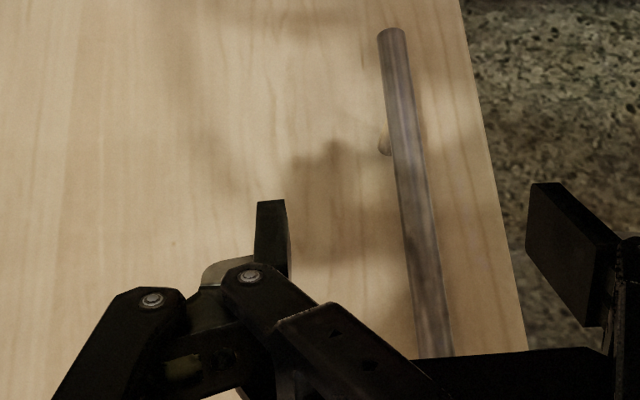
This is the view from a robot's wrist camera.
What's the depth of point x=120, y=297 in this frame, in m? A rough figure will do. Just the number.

0.11

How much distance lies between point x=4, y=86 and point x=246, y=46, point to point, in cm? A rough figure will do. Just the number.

10

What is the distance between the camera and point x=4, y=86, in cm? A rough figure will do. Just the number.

25

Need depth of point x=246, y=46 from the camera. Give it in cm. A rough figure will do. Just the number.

27

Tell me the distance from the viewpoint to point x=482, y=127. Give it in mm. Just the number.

265

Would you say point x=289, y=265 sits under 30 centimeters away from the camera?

yes

